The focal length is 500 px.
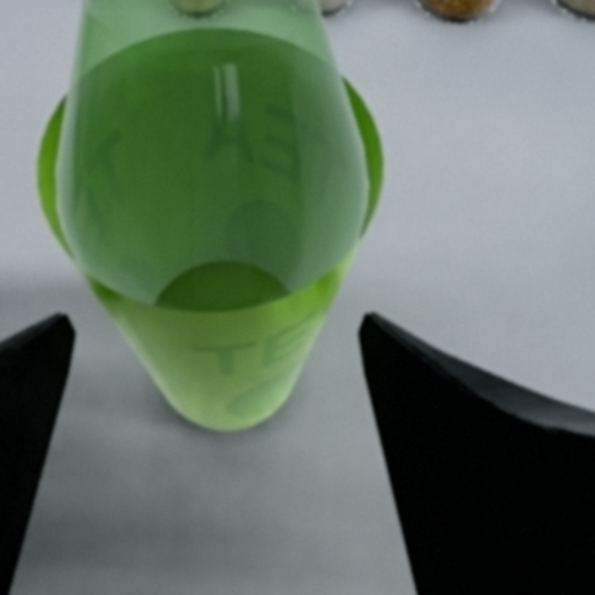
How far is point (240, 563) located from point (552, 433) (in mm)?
174

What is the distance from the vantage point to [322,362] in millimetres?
242

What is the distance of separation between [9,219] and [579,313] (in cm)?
29.6

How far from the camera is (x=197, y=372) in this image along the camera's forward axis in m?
0.119

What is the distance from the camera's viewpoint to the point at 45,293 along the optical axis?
238mm

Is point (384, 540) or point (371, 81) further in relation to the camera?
point (371, 81)

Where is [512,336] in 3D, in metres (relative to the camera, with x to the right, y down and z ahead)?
(0.101, 0.019, 0.259)

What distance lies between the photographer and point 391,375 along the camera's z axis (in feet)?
0.416

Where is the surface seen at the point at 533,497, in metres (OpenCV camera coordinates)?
(0.032, 0.028, 0.074)

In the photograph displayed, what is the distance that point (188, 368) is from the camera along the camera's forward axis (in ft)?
0.382

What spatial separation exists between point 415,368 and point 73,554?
17.2 cm

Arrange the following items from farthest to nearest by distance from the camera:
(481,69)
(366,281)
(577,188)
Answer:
(481,69), (577,188), (366,281)

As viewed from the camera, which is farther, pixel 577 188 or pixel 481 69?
pixel 481 69

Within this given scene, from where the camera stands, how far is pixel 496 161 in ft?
0.980

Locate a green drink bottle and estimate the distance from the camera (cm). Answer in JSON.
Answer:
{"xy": [207, 127], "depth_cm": 6.2}

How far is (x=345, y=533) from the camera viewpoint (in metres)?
0.216

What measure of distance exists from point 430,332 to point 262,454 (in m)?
0.100

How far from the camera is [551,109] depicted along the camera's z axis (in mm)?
318
